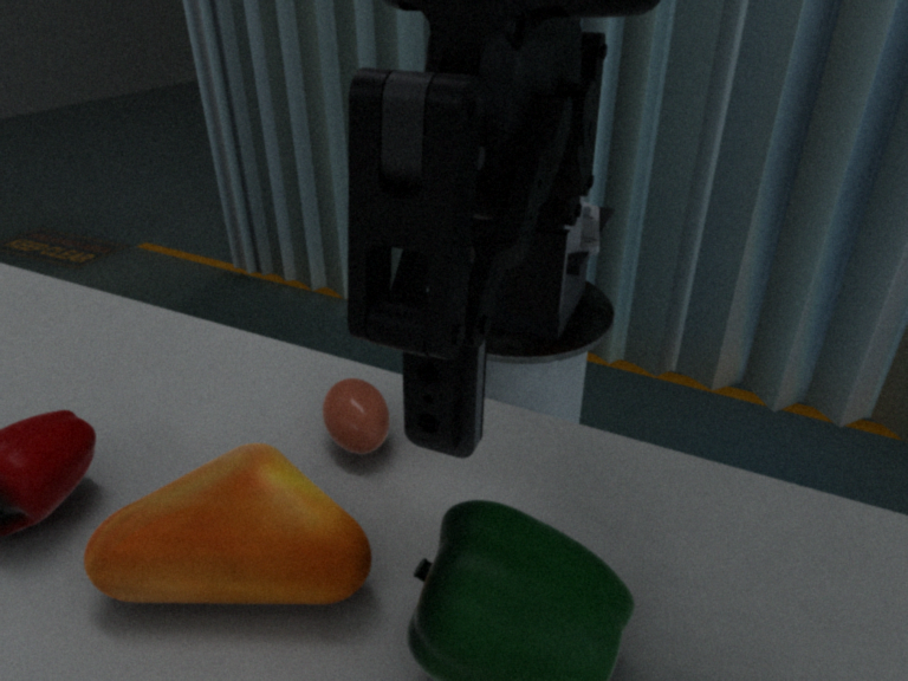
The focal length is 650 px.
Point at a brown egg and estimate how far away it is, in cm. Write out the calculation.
Location: (356, 415)
Edges: (329, 389), (383, 442)
Size in pixels = √((383 − 329)² + (442 − 389)²) = 76 px
Actual size ≈ 5.1 cm
Distance = focal length × actual size ÷ size in pixels = 650 × 5.1 ÷ 76 = 43.6 cm
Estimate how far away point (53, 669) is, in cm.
30.0
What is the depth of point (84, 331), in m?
0.57
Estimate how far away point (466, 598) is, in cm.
24.7
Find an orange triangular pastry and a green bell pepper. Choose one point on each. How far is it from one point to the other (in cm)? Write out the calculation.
Orange triangular pastry: at (263, 508), depth ≈ 31.4 cm
Green bell pepper: at (568, 603), depth ≈ 25.0 cm
Offset in the image plane ≈ 13.7 cm
Depth offset = 31.4 − 25.0 = 6.4 cm
Straight-line distance = √(offset in the image plane² + depth offset²) = √(13.7² + 6.4²) = 15.1 cm
